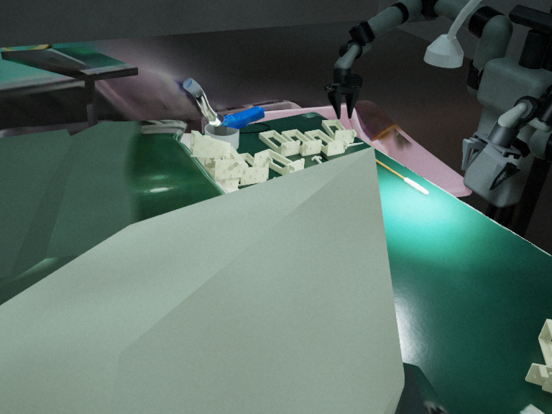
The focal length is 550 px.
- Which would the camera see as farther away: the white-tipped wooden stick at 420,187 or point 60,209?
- the white-tipped wooden stick at 420,187
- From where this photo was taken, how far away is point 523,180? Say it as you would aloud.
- one hundred sixty-two centimetres
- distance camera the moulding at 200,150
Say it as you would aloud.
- one hundred thirty-one centimetres
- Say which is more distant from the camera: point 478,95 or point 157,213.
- point 478,95
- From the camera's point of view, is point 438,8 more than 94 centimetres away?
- yes
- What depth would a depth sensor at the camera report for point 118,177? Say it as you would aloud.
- one hundred seventeen centimetres
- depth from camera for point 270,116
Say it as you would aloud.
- two hundred fourteen centimetres
